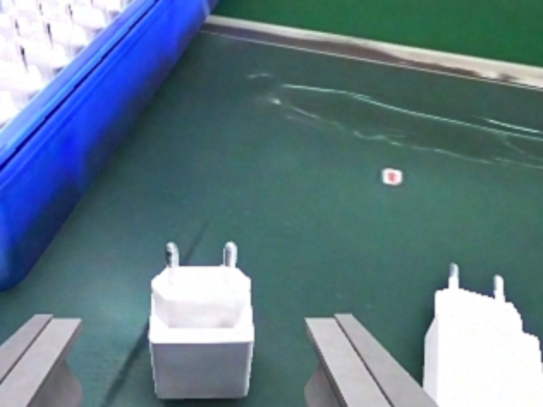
With the gripper as reference, the blue tray @ (114, 98) sits to the left.
Along the gripper's pointing direction, the white charger @ (183, 361) lies ahead of the fingertips by 0.049 m.
Measured against the claw, the point at (90, 93) lies left.
Along the gripper's pointing direction, the blue tray @ (114, 98) lies ahead of the fingertips by 0.174 m.
The point at (90, 93) has a depth from the camera of 0.258 m.
